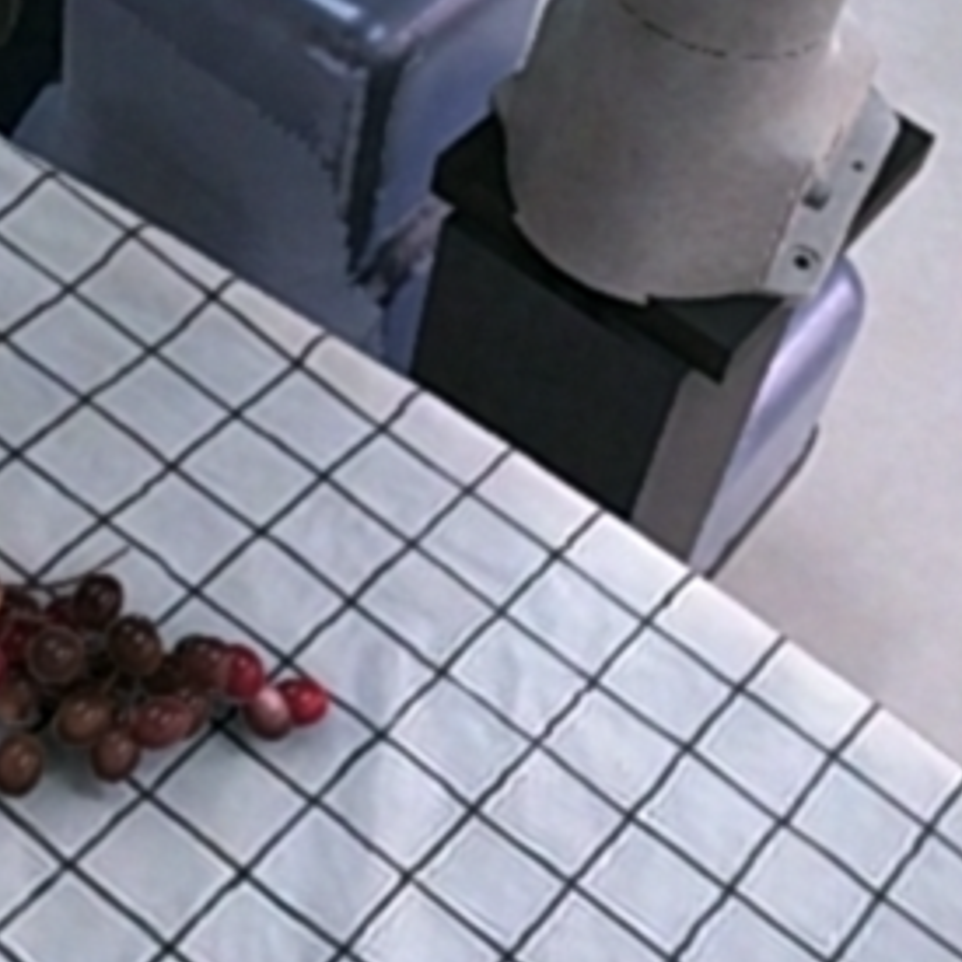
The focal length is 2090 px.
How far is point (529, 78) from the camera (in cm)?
96.9
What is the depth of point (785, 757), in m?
0.843
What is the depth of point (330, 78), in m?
1.037
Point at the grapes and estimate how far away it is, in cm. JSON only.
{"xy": [215, 669], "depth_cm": 77.0}
